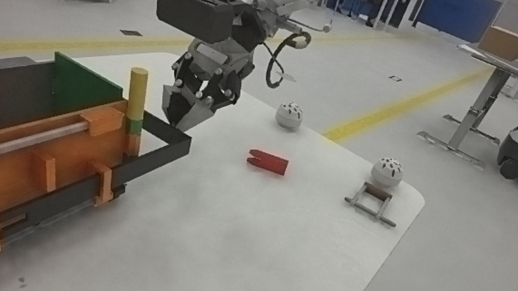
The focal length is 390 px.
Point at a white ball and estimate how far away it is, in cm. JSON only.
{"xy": [392, 173], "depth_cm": 58.5}
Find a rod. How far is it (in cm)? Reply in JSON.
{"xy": [15, 145], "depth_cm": 26.0}
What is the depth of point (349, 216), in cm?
51.1
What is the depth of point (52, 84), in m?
0.372
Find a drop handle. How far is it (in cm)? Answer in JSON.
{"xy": [366, 187], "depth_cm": 56.5}
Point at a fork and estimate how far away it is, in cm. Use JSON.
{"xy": [265, 163], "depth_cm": 53.8}
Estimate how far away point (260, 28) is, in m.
0.441
